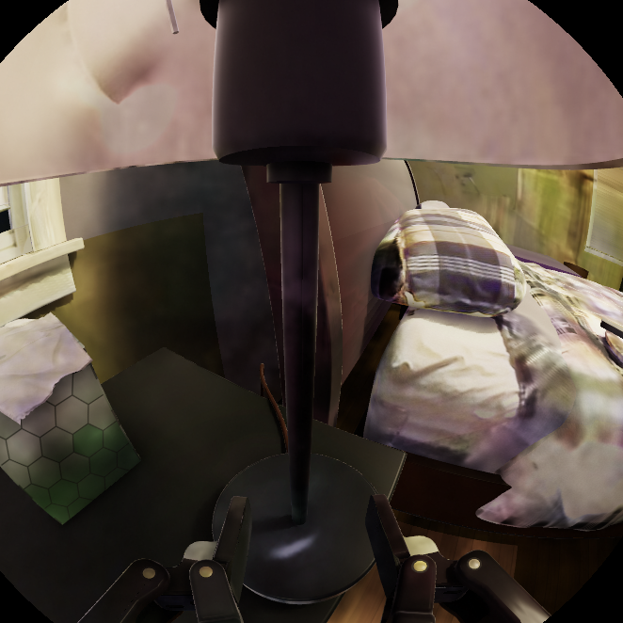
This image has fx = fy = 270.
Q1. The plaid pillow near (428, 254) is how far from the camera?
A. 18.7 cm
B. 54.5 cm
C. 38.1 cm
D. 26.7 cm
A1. B

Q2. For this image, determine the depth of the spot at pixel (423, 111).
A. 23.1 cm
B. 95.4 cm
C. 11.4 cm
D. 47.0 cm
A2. C

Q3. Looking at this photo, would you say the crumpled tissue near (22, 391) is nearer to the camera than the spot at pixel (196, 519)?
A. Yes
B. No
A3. A

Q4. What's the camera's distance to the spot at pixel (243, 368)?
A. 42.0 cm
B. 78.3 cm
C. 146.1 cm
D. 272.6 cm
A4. B

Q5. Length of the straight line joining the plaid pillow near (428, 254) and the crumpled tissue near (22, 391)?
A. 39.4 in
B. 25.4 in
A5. B

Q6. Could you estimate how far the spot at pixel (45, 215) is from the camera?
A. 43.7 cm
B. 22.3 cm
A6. B

